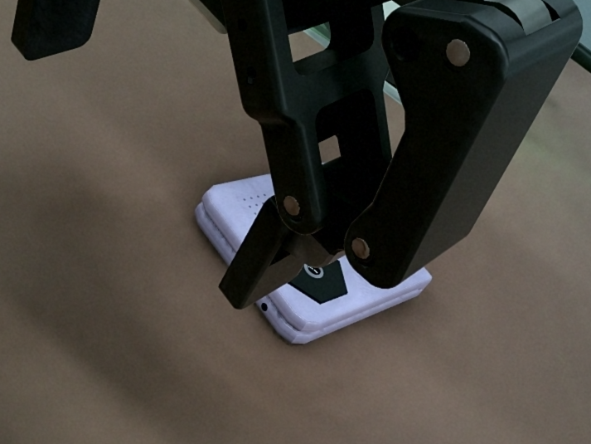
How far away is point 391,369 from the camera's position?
0.36 m

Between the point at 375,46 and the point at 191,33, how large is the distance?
0.30 m

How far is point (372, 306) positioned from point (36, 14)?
191 millimetres

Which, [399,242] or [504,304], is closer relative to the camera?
[399,242]

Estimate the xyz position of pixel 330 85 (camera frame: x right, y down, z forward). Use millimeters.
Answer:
(7, -27, 173)

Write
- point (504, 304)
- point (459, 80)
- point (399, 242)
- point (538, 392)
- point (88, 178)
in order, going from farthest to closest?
1. point (504, 304)
2. point (538, 392)
3. point (88, 178)
4. point (399, 242)
5. point (459, 80)

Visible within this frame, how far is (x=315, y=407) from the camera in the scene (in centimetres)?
33.1

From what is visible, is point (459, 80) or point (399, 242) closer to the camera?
point (459, 80)

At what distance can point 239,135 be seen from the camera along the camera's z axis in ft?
1.40

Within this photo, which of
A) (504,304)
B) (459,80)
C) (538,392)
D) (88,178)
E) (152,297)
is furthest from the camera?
(504,304)

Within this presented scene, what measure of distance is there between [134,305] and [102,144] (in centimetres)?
8.5

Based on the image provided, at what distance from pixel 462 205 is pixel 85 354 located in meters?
0.17

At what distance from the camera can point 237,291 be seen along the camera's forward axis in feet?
0.68

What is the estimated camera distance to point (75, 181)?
352 millimetres

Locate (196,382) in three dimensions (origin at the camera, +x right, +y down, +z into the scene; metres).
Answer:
(-0.035, 0.056, 0.312)

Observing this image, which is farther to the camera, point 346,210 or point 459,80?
point 346,210

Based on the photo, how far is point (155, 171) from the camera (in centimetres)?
37.8

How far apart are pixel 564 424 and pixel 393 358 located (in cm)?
8.9

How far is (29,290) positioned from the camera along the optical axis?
305 millimetres

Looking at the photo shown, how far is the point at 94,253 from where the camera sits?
33.0 cm

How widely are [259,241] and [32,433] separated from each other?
0.12 metres

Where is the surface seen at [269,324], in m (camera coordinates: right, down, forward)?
(-0.010, 0.040, 0.349)

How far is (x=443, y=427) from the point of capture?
0.36 meters
